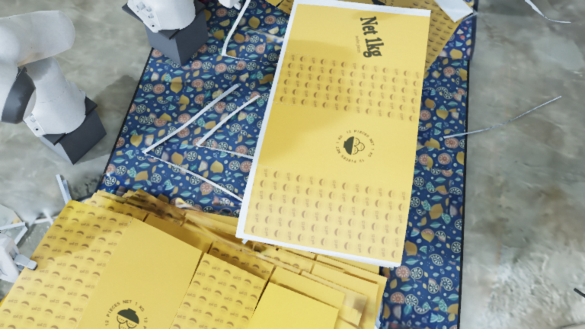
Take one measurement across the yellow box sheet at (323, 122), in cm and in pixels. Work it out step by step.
True size ≈ 39.8 cm
Edge pixels: (269, 114), (417, 138)
Size in pixels = √((417 - 269)² + (138 - 114)²) = 150 px
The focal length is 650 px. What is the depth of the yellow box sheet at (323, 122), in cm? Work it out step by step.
Depth = focal length × true size / size in pixels = 650 × 39.8 / 150 = 172.5 cm
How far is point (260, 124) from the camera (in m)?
2.026
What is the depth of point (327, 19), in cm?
192.0
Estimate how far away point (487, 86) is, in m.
2.114
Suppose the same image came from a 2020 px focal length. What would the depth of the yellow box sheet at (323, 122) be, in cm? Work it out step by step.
Depth = focal length × true size / size in pixels = 2020 × 39.8 / 150 = 536.0 cm
